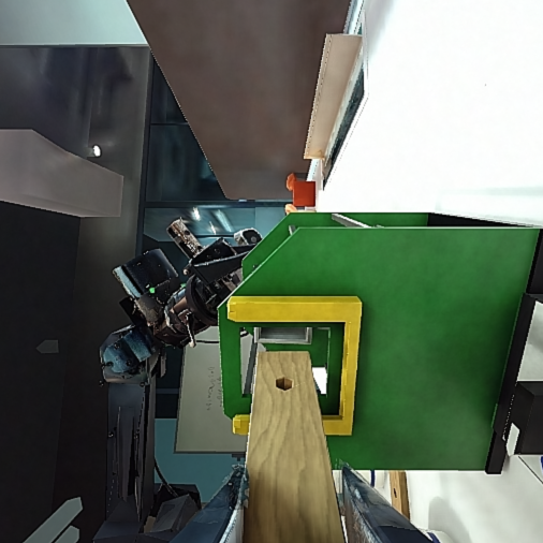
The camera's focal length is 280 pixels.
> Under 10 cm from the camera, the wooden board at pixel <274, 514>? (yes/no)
Yes
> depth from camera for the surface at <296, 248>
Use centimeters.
12.4 cm
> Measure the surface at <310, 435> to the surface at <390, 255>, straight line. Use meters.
0.079 m
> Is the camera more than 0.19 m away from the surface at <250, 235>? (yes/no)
Yes
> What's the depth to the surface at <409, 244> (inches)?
4.8 in
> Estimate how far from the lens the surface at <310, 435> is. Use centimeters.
9.6 cm
